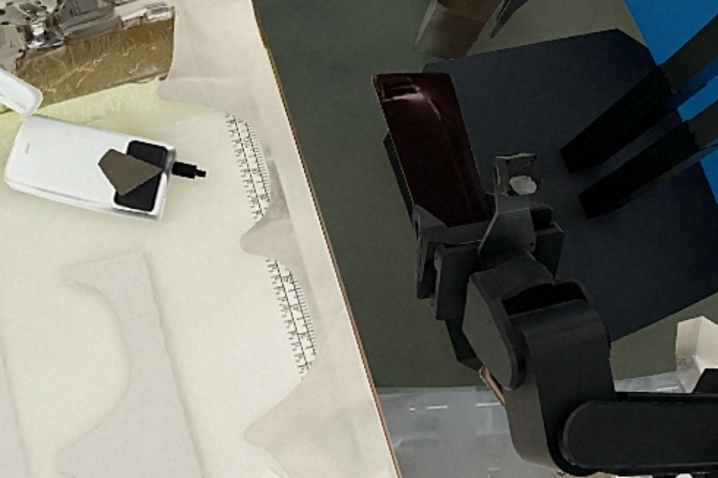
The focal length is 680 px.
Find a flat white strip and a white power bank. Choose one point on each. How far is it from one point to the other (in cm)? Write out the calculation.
Flat white strip: at (206, 70), depth ≈ 63.7 cm
White power bank: at (63, 177), depth ≈ 55.9 cm
Gap across the image ≈ 15.3 cm
Depth gap = 63.7 − 55.9 = 7.8 cm
Total distance = √(gap across the image² + depth gap²) = √(15.3² + 7.8²) = 17.2 cm
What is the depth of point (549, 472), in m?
0.646
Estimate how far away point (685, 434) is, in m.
0.373
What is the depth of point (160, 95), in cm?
62.3
